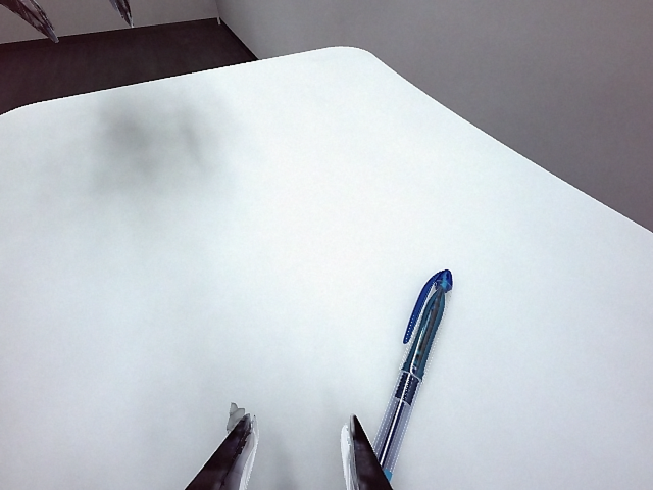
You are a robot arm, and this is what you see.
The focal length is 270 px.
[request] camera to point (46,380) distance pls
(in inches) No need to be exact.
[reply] 5 in
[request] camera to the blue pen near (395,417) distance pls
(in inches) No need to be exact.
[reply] 4 in
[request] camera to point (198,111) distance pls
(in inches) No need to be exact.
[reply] 11 in
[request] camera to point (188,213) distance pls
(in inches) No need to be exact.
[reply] 8 in
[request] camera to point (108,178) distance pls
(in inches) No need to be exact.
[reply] 9 in
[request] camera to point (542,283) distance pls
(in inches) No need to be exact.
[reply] 6 in
